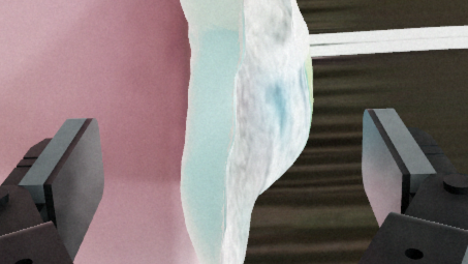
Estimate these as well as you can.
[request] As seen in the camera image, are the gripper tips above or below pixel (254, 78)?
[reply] below
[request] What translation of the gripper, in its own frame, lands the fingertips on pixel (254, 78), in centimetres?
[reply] 0.6 right, 1.3 up, 1.7 forward
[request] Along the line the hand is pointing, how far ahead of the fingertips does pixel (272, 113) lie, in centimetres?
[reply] 1.9
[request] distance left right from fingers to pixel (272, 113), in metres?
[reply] 0.011 right
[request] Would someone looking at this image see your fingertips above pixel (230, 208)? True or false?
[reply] true
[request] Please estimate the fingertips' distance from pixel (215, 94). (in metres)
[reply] 0.015
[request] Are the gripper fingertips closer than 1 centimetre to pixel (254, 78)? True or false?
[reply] false
